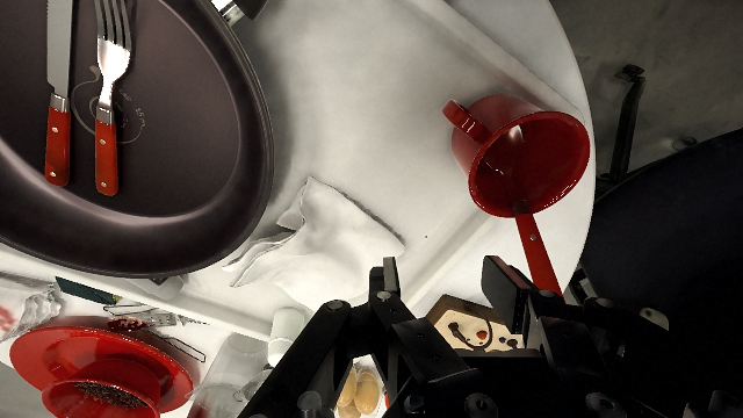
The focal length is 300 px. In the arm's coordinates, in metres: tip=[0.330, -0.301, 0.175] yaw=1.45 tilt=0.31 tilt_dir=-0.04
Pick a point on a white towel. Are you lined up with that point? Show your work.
White towel: pixel (333, 237)
Spot straight below the gripper: (402, 152)
Error right in the image ≈ -0.076 m
Error up in the image ≈ -0.096 m
Image right, in the arm's axes = (cos(yaw), sin(yaw)) = (cos(1.45), sin(1.45)) = (0.121, 0.993)
Image up, in the arm's axes = (-sin(yaw), cos(yaw)) = (-0.993, 0.121)
Move = error right · image right + error up · image up = -0.076 · (0.121, 0.993) + (-0.096) · (-0.993, 0.121) = (0.086, -0.087) m
Goal = tip + move = (0.330, -0.301) + (0.086, -0.087) = (0.416, -0.388) m
Distance to move = √(0.086² + (-0.087)²) = 0.122 m
Lined up (within 0.02 m)? 0.122 ≥ 0.02, so no
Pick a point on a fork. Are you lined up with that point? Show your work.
Fork: pixel (106, 130)
Spot straight below the gripper: (402, 152)
Error right in the image ≈ -0.268 m
Error up in the image ≈ 0.035 m
Image right, in the arm's axes = (cos(yaw), sin(yaw)) = (cos(1.45), sin(1.45)) = (0.121, 0.993)
Image up, in the arm's axes = (-sin(yaw), cos(yaw)) = (-0.993, 0.121)
Move = error right · image right + error up · image up = -0.268 · (0.121, 0.993) + 0.035 · (-0.993, 0.121) = (-0.067, -0.262) m
Goal = tip + move = (0.330, -0.301) + (-0.067, -0.262) = (0.263, -0.563) m
Distance to move = √((-0.067)² + (-0.262)²) = 0.270 m
Lined up (within 0.02 m)? 0.270 ≥ 0.02, so no
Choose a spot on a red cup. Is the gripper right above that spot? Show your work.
Red cup: pixel (536, 180)
Spot straight below the gripper: (402, 152)
Error right in the image ≈ 0.117 m
Error up in the image ≈ -0.009 m
Image right, in the arm's axes = (cos(yaw), sin(yaw)) = (cos(1.45), sin(1.45)) = (0.121, 0.993)
Image up, in the arm's axes = (-sin(yaw), cos(yaw)) = (-0.993, 0.121)
Move = error right · image right + error up · image up = 0.117 · (0.121, 0.993) + (-0.009) · (-0.993, 0.121) = (0.023, 0.115) m
Goal = tip + move = (0.330, -0.301) + (0.023, 0.115) = (0.353, -0.186) m
Distance to move = √(0.023² + 0.115²) = 0.117 m
Lined up (within 0.02 m)? 0.117 ≥ 0.02, so no
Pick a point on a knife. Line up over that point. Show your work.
Knife: pixel (55, 66)
Spot straight below the gripper: (402, 152)
Error right in the image ≈ -0.291 m
Error up in the image ≈ 0.086 m
Image right, in the arm's axes = (cos(yaw), sin(yaw)) = (cos(1.45), sin(1.45)) = (0.121, 0.993)
Image up, in the arm's axes = (-sin(yaw), cos(yaw)) = (-0.993, 0.121)
Move = error right · image right + error up · image up = -0.291 · (0.121, 0.993) + 0.086 · (-0.993, 0.121) = (-0.121, -0.279) m
Goal = tip + move = (0.330, -0.301) + (-0.121, -0.279) = (0.209, -0.580) m
Distance to move = √((-0.121)² + (-0.279)²) = 0.304 m
Lined up to begin with (within 0.02 m)? 0.304 ≥ 0.02, so no
